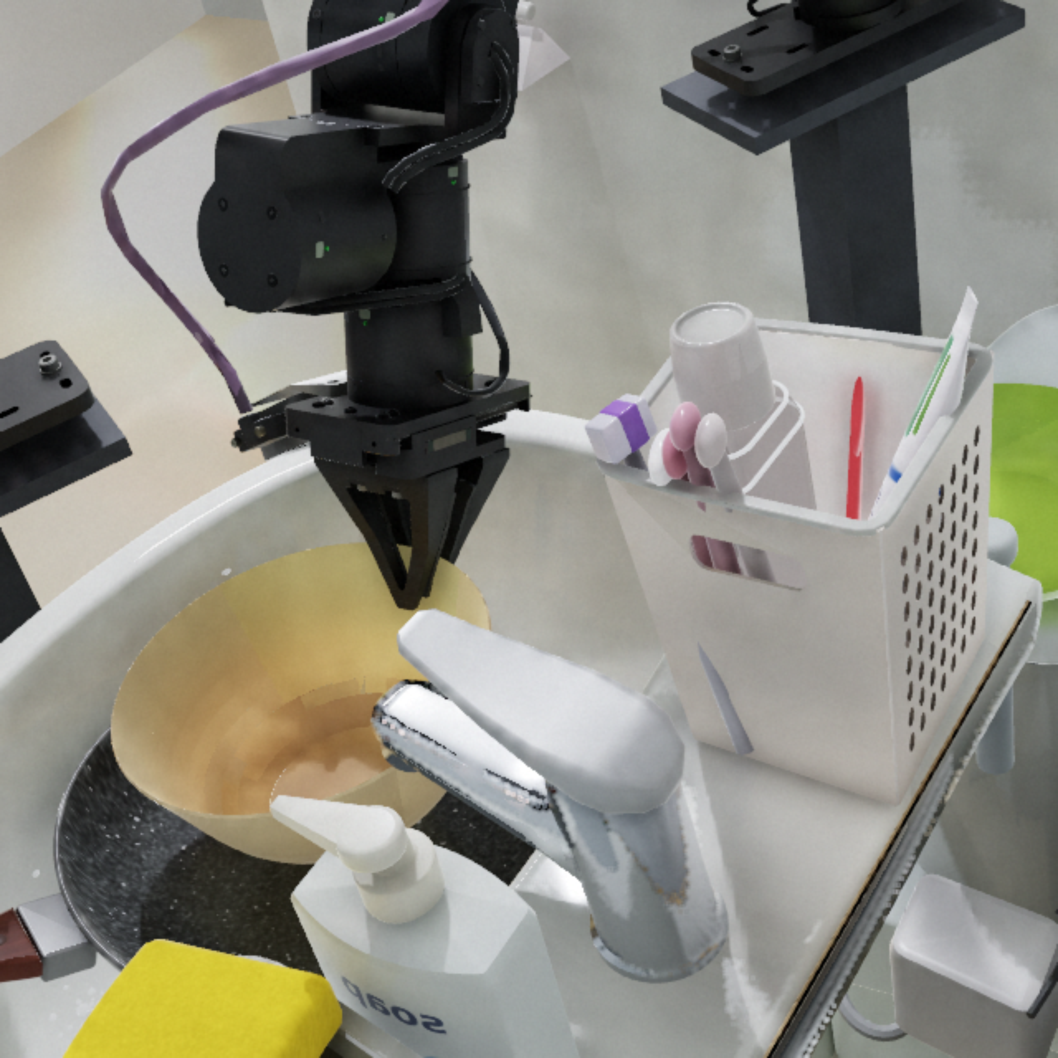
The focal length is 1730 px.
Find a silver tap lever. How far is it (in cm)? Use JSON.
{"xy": [600, 756], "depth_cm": 56.4}
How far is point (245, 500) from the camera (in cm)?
87.6
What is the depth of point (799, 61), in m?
1.027
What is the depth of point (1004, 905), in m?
1.003
